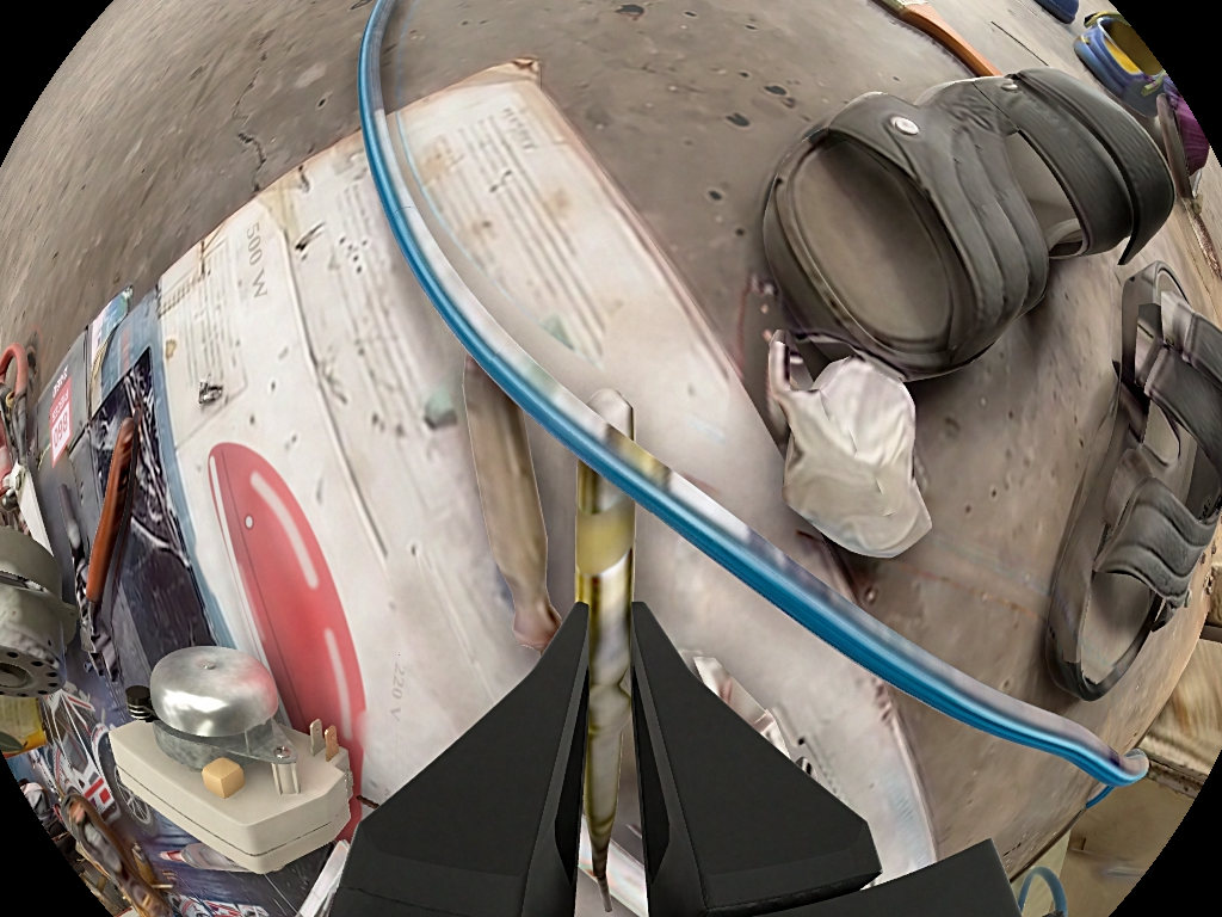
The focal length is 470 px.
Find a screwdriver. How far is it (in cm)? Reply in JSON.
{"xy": [492, 445], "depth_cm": 11.2}
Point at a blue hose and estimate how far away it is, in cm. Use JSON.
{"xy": [1059, 733], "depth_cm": 6.3}
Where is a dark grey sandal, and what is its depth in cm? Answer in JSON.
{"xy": [872, 250], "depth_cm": 11.4}
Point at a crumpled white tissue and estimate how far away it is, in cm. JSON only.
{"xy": [863, 428], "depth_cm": 10.2}
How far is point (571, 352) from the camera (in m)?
0.129
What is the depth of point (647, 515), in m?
0.125
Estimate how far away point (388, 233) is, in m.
0.134
